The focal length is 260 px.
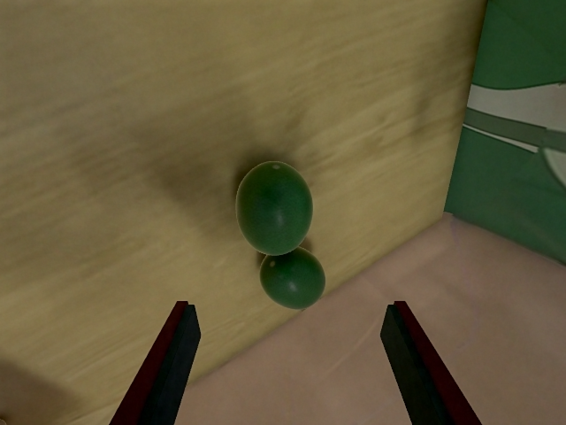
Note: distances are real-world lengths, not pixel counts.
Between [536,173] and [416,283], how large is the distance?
0.546 feet

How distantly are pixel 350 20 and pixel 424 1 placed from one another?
2.69 inches

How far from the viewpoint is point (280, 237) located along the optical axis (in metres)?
0.174

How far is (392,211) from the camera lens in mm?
322

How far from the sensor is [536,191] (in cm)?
27.1

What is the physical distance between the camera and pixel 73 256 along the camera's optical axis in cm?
17.4

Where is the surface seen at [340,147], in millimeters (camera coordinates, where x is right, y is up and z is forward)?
(51, 57, 233)

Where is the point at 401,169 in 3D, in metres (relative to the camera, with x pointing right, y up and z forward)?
(0.129, 0.047, 0.289)

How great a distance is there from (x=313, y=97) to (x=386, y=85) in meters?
0.072

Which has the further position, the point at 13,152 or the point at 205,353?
the point at 205,353

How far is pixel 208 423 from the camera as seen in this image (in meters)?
0.274

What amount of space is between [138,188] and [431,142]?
288 millimetres

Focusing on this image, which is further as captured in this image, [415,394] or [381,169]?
[381,169]

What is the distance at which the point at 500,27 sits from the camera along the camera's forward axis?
0.228m

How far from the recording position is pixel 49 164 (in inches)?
5.65

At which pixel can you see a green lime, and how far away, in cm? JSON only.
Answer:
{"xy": [279, 201], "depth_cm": 16.5}

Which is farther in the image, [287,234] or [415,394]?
[287,234]

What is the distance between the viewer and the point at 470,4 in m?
0.220
